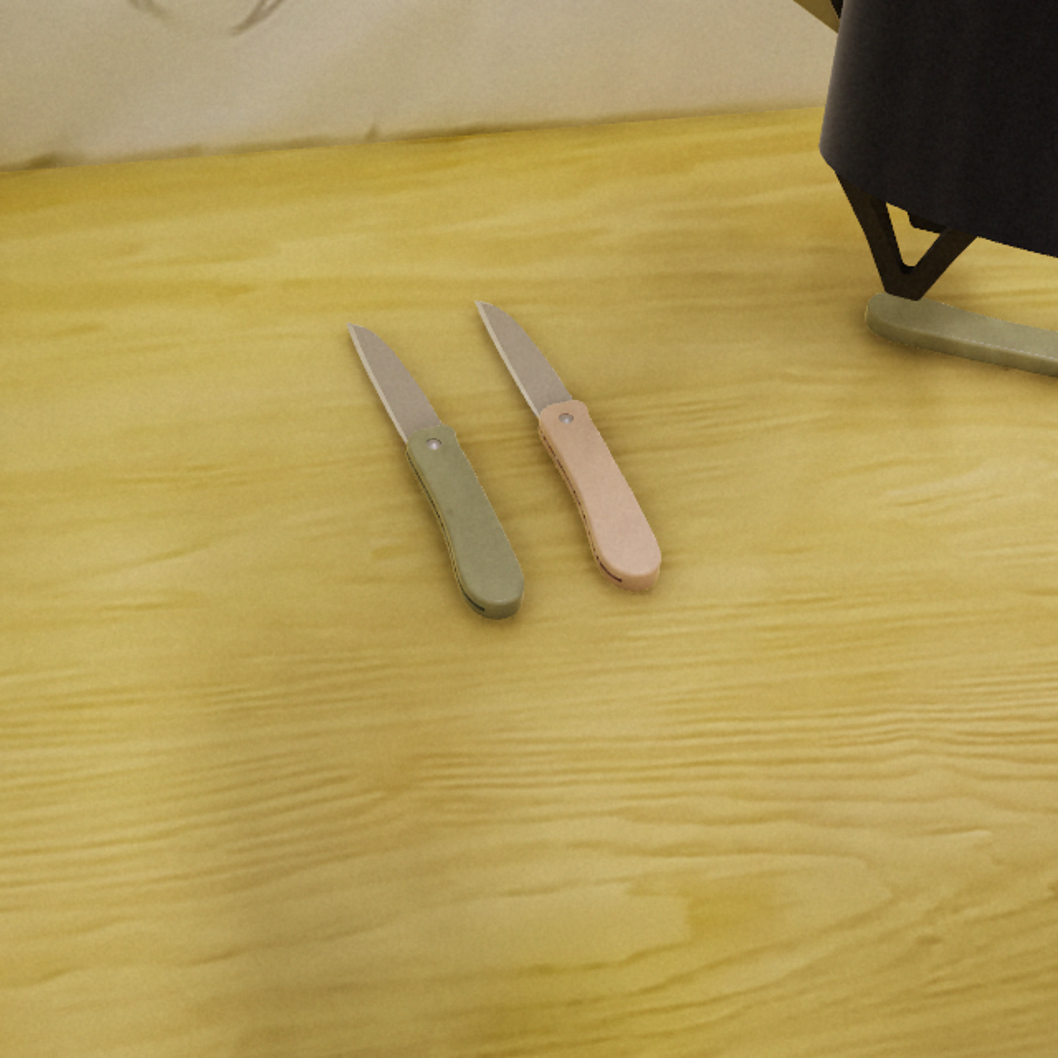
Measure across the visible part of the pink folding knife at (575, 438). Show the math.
Real span ≈ 2.1 cm
Edges: (548, 451), (596, 428)
Apparent span = sqrt((596 - 548)^2 + (451 - 428)^2) = 53 px
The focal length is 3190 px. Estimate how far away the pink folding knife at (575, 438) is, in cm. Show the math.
Distance = focal length * real span / apparent span = 3190 * 2.1 / 53 = 126.4 cm
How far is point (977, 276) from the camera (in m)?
1.358
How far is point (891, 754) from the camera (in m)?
1.150
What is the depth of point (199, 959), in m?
1.058
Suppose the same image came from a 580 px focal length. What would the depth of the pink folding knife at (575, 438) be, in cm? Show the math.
Distance = focal length * real span / apparent span = 580 * 2.1 / 53 = 23.0 cm
